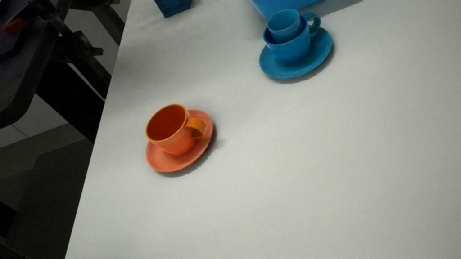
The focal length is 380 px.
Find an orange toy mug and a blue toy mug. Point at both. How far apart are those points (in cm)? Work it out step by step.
Orange toy mug: at (180, 129), depth ≈ 44.7 cm
Blue toy mug: at (291, 50), depth ≈ 47.2 cm
Offset in the image plane ≈ 16.6 cm
Depth offset = 47.2 - 44.7 = 2.5 cm
Distance = sqrt(offset in the image plane^2 + depth offset^2) = sqrt(16.6^2 + 2.5^2) = 16.8 cm
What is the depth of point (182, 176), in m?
0.46
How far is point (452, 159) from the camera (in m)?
0.34
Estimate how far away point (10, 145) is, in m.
2.03
